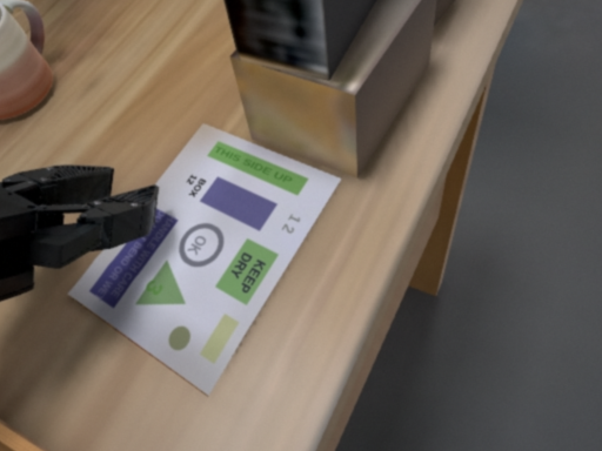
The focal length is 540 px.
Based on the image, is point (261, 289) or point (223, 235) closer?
point (261, 289)

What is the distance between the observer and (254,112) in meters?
0.445

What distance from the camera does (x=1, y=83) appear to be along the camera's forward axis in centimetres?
49.6

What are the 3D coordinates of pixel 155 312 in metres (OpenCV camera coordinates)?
(-0.106, 0.064, 0.394)

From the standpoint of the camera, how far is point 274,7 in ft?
1.136

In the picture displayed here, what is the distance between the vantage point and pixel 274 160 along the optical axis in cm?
46.1

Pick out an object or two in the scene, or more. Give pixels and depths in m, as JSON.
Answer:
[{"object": "brown box", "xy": [381, 52], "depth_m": 0.389}, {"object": "white sticker sheet", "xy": [234, 223], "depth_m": 0.429}]

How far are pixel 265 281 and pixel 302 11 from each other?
0.187 meters

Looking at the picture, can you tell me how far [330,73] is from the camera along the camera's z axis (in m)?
0.377

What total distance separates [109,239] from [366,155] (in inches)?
8.25

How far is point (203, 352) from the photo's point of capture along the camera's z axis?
37.3 cm

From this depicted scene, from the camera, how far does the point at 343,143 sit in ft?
1.368

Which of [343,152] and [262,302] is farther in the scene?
[343,152]

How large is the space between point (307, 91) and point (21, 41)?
29.5cm

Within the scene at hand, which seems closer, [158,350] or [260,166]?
[158,350]

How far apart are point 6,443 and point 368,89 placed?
0.331 meters

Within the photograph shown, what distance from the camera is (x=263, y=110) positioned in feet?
1.433

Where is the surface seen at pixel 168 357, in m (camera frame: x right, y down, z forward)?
(-0.092, 0.092, 0.375)
